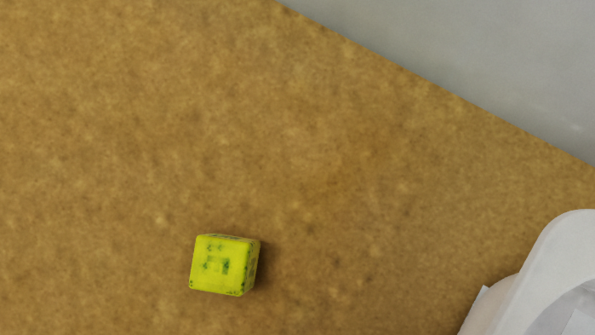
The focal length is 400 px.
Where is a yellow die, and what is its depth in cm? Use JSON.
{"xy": [237, 258], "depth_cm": 26.1}
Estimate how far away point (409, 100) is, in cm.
29.6
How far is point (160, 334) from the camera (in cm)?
29.8
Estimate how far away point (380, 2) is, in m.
0.229
